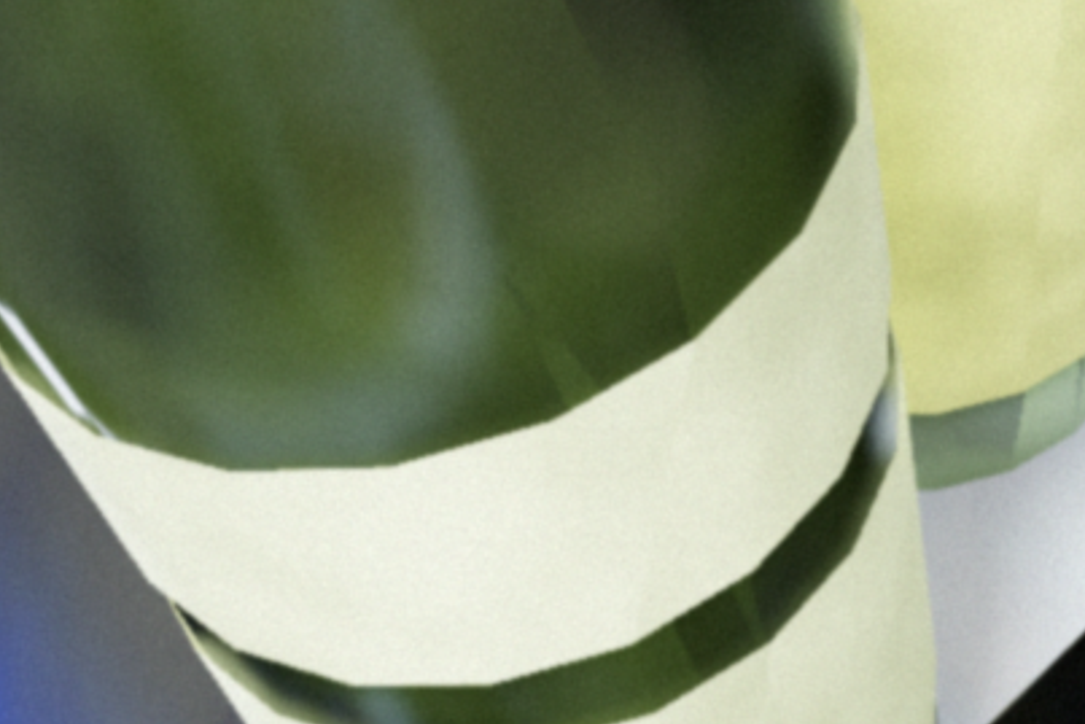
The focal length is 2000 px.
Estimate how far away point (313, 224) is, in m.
0.121
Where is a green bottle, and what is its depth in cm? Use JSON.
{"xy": [561, 510], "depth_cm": 14.3}
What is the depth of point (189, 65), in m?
0.116
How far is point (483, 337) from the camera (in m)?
0.128
